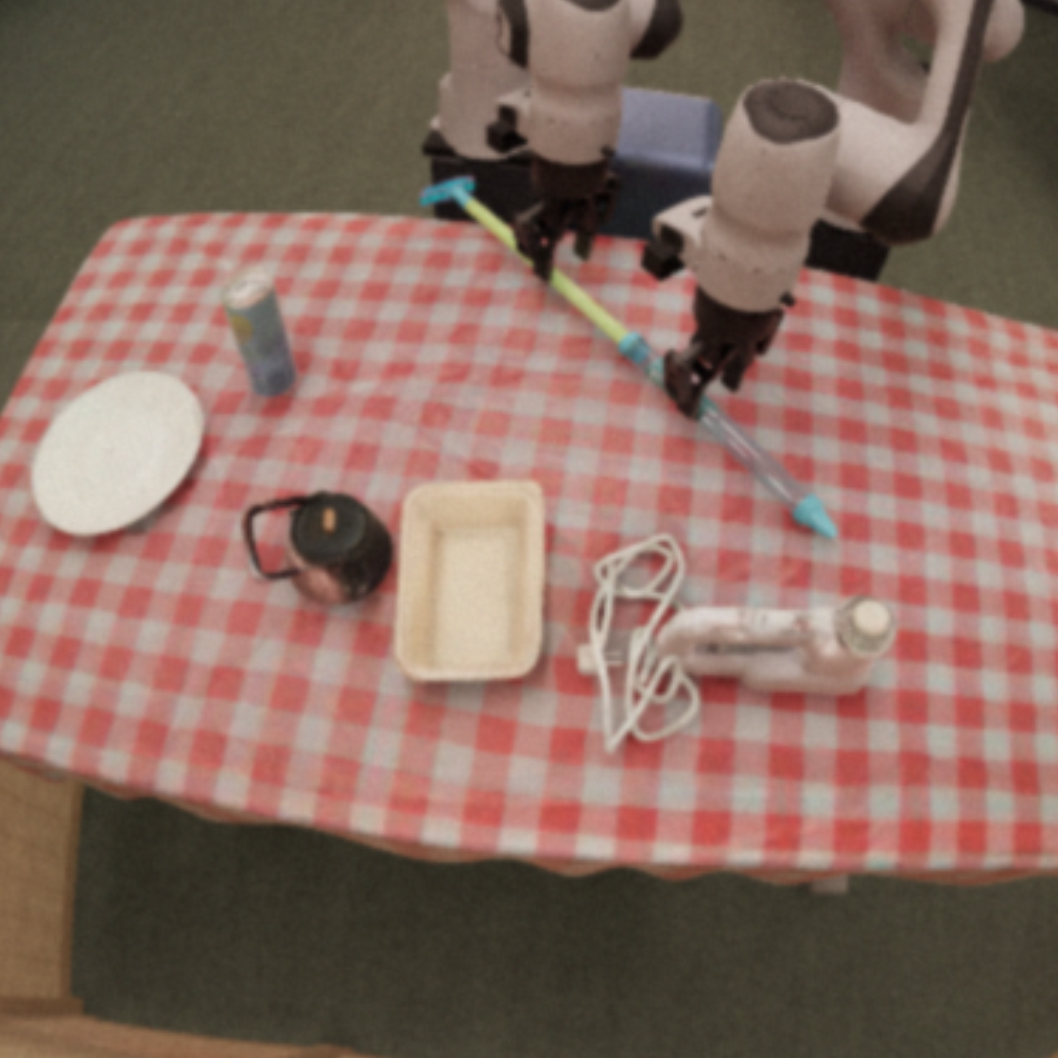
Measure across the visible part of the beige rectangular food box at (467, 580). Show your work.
Actual span ≈ 12.5 cm
Opposite edges: (397, 580), (543, 580)
Apparent span = 543 - 397 = 146 px
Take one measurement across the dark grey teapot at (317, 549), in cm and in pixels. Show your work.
Actual span ≈ 9.9 cm
Opposite edges: (317, 491), (317, 604)
Apparent span = 604 - 491 = 113 px
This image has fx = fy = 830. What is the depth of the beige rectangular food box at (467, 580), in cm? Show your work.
Depth = focal length * actual span / apparent span = 830 * 12.5 / 146 = 71.1 cm
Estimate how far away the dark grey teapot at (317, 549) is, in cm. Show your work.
Depth = focal length * actual span / apparent span = 830 * 9.9 / 113 = 72.7 cm
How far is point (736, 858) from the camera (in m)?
0.657
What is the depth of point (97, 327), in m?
0.837
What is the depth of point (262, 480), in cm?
76.6
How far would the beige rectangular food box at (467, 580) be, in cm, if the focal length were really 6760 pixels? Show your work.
Depth = focal length * actual span / apparent span = 6760 * 12.5 / 146 = 578.8 cm
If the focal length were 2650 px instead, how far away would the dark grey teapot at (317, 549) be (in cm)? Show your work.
Depth = focal length * actual span / apparent span = 2650 * 9.9 / 113 = 232.2 cm
